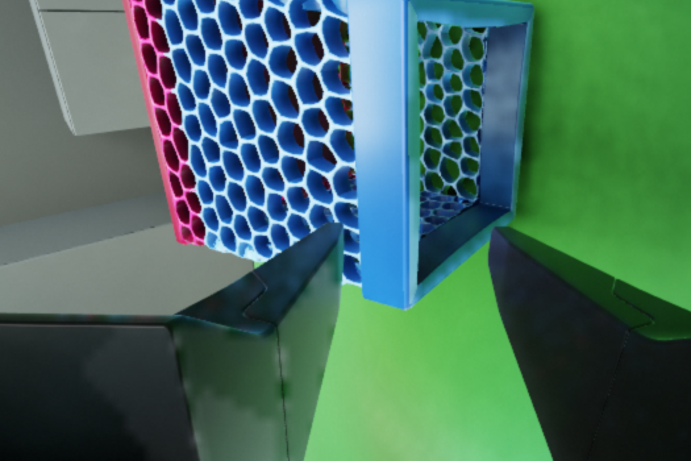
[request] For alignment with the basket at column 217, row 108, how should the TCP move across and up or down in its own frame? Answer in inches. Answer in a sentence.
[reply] In gripper coordinates, pointing the fingers straight at the basket at column 217, row 108 calls for a shift of 2.9 in to the left and 0.7 in up.
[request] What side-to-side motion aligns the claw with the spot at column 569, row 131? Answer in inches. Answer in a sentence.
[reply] Measured left/right from the fingertips, the spot at column 569, row 131 sits 2.7 in to the right.
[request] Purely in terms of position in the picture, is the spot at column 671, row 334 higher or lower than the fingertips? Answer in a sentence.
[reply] The spot at column 671, row 334 is lower in the picture.
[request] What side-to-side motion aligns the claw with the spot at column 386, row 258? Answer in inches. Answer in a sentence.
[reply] Measured left/right from the fingertips, the spot at column 386, row 258 sits 0.3 in to the left.
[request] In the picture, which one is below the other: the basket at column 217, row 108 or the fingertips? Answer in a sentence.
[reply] In the picture, the fingertips are below the basket at column 217, row 108.
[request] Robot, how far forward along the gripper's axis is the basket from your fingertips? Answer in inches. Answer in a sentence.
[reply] Depth-wise, along the approach, the basket lies in front of the fingers by 3.1 in.
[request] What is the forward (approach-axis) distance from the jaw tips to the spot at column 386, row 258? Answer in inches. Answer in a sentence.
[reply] Moving straight along its axis, the tool tip reaches the level of the spot at column 386, row 258 after 0.9 in.
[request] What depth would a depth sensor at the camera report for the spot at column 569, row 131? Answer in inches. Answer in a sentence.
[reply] The distance from the camera to the spot at column 569, row 131 is 6.9 in.
